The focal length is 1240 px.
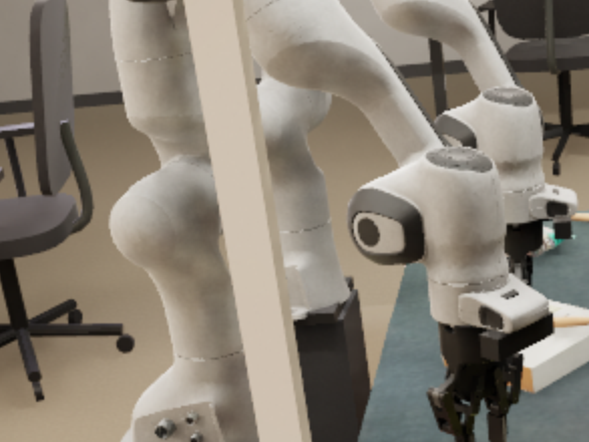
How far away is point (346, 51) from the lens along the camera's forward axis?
53.17 inches

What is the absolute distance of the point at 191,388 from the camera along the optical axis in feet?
5.310

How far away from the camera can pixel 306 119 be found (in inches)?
79.26

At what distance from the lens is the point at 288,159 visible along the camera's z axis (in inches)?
78.74

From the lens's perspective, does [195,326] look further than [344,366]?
No

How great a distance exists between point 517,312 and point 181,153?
1.730 ft

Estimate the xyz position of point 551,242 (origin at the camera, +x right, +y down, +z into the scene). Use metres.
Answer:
(0.465, 0.037, 2.218)

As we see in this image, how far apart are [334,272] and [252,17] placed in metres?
0.832

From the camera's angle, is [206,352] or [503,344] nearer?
[503,344]

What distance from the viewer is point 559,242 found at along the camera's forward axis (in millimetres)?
2227

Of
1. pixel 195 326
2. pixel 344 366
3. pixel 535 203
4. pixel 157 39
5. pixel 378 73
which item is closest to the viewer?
pixel 378 73

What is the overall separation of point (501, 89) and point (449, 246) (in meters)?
0.490

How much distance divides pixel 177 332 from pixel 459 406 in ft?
1.392

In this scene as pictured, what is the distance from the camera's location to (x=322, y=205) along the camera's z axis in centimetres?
207.2

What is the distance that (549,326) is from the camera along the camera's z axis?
1300mm

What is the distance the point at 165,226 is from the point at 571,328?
25.99 inches

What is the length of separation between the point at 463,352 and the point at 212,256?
378 millimetres

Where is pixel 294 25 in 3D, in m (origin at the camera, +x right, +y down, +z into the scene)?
(0.001, -0.205, 1.322)

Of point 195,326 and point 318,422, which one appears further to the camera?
point 318,422

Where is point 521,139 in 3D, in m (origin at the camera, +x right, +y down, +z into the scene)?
(0.306, -0.111, 1.664)

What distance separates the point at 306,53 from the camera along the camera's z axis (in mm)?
1331

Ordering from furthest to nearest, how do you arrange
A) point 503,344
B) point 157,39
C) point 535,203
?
point 535,203 > point 157,39 > point 503,344

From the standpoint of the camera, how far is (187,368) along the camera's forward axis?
161.6 centimetres
